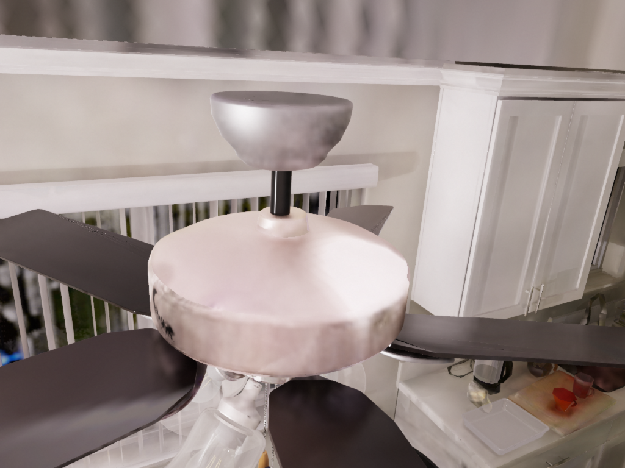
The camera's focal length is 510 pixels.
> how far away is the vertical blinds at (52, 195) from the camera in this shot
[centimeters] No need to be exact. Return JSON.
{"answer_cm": 149}
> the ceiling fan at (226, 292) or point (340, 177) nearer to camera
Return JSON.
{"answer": "ceiling fan at (226, 292)"}
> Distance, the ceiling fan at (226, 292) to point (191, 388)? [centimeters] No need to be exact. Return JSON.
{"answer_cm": 11}
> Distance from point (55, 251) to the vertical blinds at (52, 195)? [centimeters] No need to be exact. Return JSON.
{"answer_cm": 78}
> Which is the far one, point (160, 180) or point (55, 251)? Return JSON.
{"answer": "point (160, 180)"}
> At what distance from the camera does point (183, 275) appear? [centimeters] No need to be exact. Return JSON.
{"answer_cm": 49}
